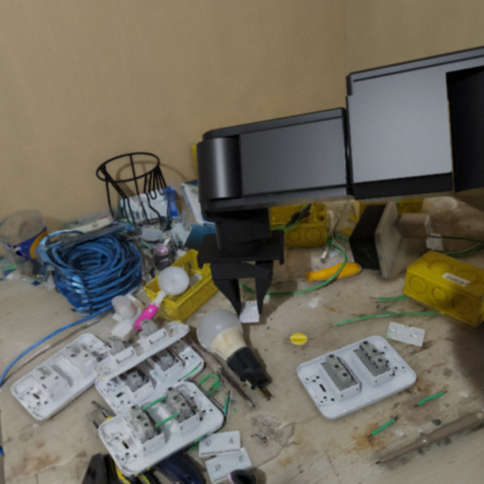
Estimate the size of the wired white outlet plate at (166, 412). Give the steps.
Physical span ≈ 11.7 cm
Opposite edges: (111, 455), (207, 398)
Span in pixels = √((207 − 111)² + (455 − 398)²) = 112 px
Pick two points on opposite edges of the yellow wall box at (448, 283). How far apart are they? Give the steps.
Physical span ≈ 7.2 cm
Opposite edges: (437, 309), (460, 260)
Span in pixels = √((460 − 437)² + (309 − 260)²) = 54 px
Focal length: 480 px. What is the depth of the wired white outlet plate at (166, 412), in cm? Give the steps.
Distance = focal length × physical span ÷ span in pixels = 480 × 11.7 ÷ 112 = 50.1 cm
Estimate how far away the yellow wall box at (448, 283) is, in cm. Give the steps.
Distance = focal length × physical span ÷ span in pixels = 480 × 7.2 ÷ 54 = 64.0 cm
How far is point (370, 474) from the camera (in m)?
0.46
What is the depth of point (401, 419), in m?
0.51
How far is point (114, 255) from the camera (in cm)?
72.5
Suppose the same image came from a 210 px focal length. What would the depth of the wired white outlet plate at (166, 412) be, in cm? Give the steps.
Distance = focal length × physical span ÷ span in pixels = 210 × 11.7 ÷ 112 = 21.9 cm
